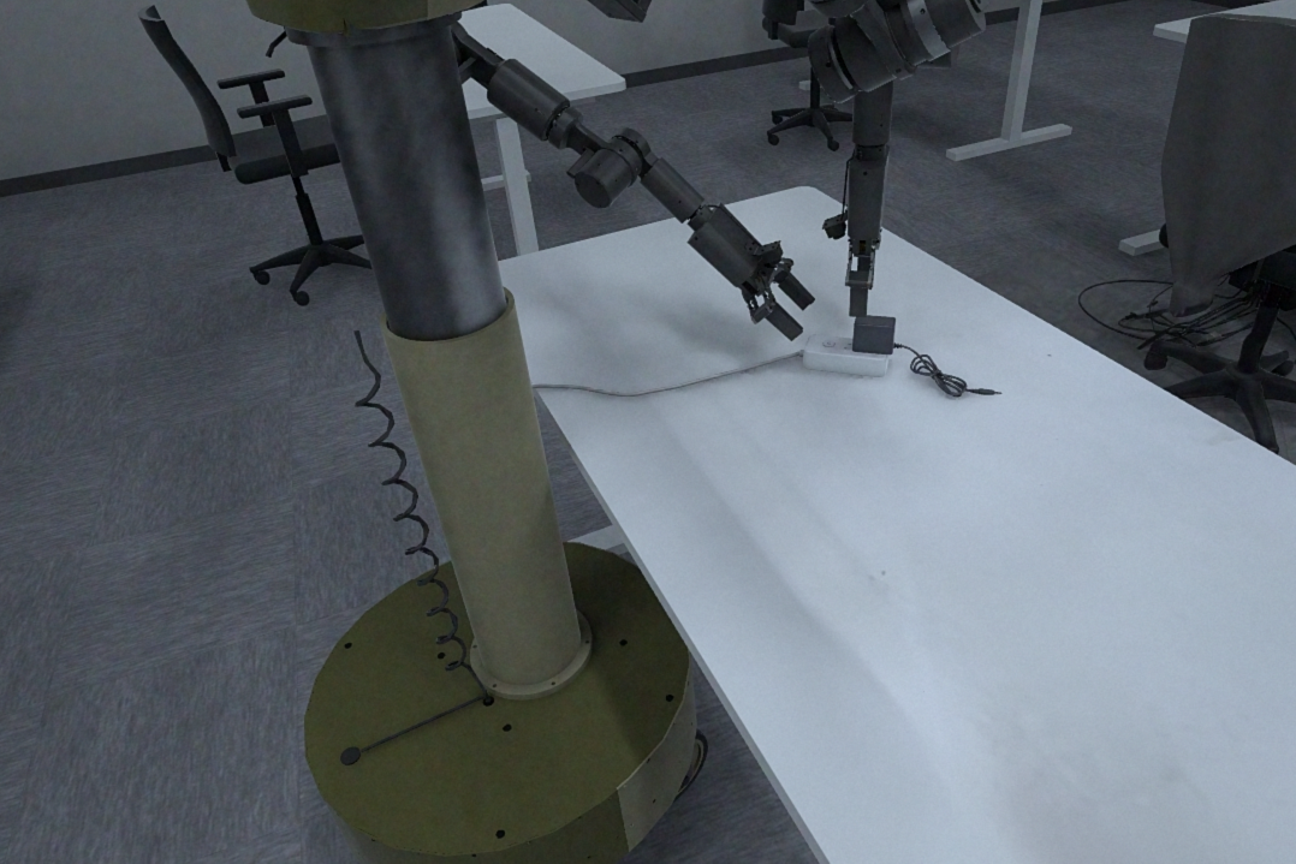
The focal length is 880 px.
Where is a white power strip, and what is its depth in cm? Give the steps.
Pixel: (830, 352)
Endpoints: (799, 350), (888, 360)
Size in pixels = √((888 − 799)² + (360 − 350)²) = 90 px
True size ≈ 13.1 cm
Distance from the camera = focal length × true size / size in pixels = 880 × 13.1 / 90 = 128.1 cm
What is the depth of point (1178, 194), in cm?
197.9
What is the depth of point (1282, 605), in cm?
88.3
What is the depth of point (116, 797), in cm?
164.4
